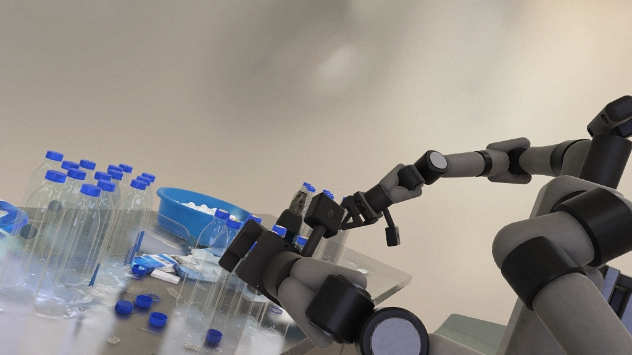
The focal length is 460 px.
Relative to the camera, the plain water bottle near (54, 296) sits at a depth of 69.2 cm.
Seen from the camera, the blue printed label near (164, 264) lies at a depth of 106.1 cm.
Comparing the surface at (361, 199) with the surface at (553, 263), the object at greater depth is the surface at (361, 199).
Relative to the camera, the surface at (141, 238) sits at a depth of 99.4 cm.
Of the surface at (414, 190) and the surface at (506, 241), the camera is closer to the surface at (506, 241).
Along the camera's viewing axis, the surface at (554, 269) is 57.7 cm out.
